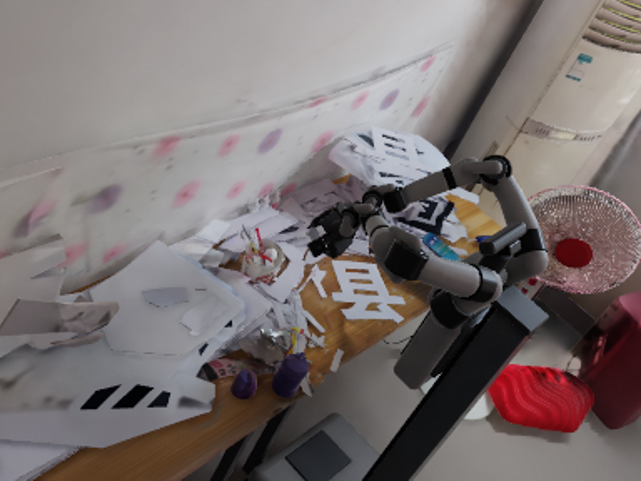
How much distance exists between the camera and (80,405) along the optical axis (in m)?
1.998

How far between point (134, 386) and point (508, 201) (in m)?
1.082

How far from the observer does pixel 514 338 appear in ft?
6.937

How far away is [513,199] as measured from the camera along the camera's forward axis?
223.3cm

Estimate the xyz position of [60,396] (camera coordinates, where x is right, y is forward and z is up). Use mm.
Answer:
(-619, 1993, -372)

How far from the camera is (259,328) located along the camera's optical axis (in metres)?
2.421

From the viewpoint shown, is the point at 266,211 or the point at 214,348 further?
the point at 266,211

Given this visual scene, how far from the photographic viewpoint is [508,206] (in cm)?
223.5

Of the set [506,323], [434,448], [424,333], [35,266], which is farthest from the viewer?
[434,448]

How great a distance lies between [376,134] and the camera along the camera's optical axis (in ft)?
9.649

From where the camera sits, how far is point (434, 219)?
308.9cm

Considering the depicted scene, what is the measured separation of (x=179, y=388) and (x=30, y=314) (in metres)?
0.440

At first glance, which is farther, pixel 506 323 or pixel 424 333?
pixel 424 333

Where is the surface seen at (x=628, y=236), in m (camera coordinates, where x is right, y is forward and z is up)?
(1.033, 2.826, 0.014)

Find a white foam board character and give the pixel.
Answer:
(376, 284)

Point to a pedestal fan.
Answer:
[596, 241]

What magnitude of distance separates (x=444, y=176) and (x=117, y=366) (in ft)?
3.289

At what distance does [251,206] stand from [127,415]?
907mm

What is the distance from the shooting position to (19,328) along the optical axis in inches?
73.94
